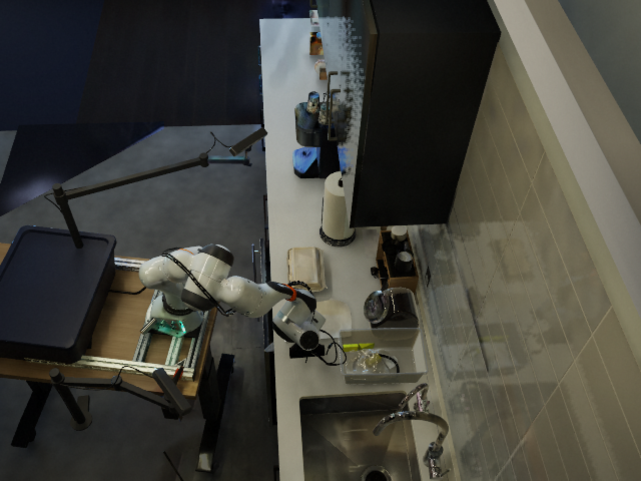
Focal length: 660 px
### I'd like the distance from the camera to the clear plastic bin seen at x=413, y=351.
2.63 m

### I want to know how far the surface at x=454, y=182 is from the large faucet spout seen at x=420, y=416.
0.74 m

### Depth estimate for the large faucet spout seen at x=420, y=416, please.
2.06 m

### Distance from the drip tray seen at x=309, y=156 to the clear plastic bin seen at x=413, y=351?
1.15 m

